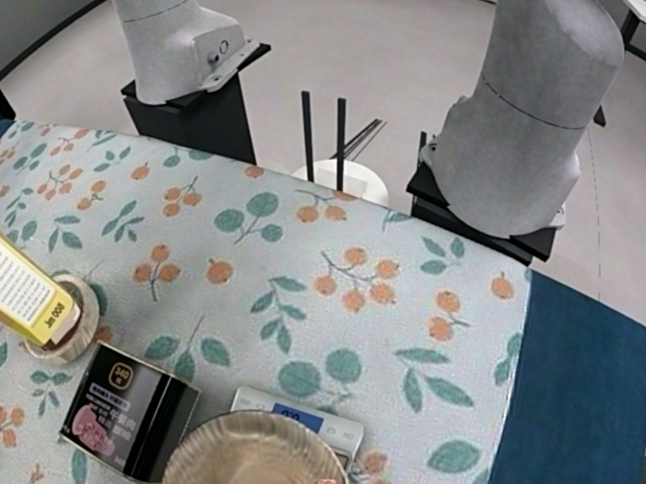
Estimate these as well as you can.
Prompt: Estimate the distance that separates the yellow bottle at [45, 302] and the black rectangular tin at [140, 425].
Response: Around 14.3 cm.

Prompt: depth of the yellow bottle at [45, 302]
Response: The yellow bottle at [45, 302] sits about 26.0 cm away.

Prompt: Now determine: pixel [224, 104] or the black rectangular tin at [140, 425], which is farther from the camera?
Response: I think pixel [224, 104].

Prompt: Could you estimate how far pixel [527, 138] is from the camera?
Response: Pixel [527, 138] sits about 27.8 cm away.

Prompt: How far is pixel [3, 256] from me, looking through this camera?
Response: 21.0 cm from the camera.

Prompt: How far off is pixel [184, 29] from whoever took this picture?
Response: Maybe 45.1 cm.

